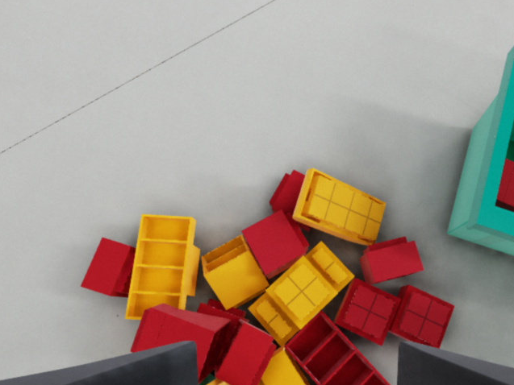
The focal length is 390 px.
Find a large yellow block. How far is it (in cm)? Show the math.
Position in the image: (319, 203)
Endpoints: (330, 234), (349, 185)
Size in pixels = sqrt((349 - 330)**2 + (234 - 185)**2) = 53 px
Actual size ~ 3.4 cm
Distance from the camera = focal length * actual size / size in pixels = 390 * 3.4 / 53 = 25.0 cm
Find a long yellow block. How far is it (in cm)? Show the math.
Position in the image: (165, 270)
Endpoints: (133, 264), (197, 272)
Size in pixels = sqrt((197 - 133)**2 + (272 - 264)**2) = 64 px
Actual size ~ 4.1 cm
Distance from the camera = focal length * actual size / size in pixels = 390 * 4.1 / 64 = 25.0 cm
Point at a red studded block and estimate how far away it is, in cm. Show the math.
Position in the image: (358, 314)
Endpoints: (343, 299), (391, 322)
Size in pixels = sqrt((391 - 343)**2 + (322 - 299)**2) = 53 px
Actual size ~ 3.3 cm
Distance from the camera = focal length * actual size / size in pixels = 390 * 3.3 / 53 = 24.3 cm
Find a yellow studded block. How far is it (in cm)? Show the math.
Position in the image: (278, 304)
Endpoints: (263, 327), (337, 258)
Size in pixels = sqrt((337 - 263)**2 + (327 - 258)**2) = 101 px
Actual size ~ 6.4 cm
Distance from the camera = focal length * actual size / size in pixels = 390 * 6.4 / 101 = 24.7 cm
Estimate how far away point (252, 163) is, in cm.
29.2
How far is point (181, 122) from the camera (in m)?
0.299
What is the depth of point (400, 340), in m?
0.264
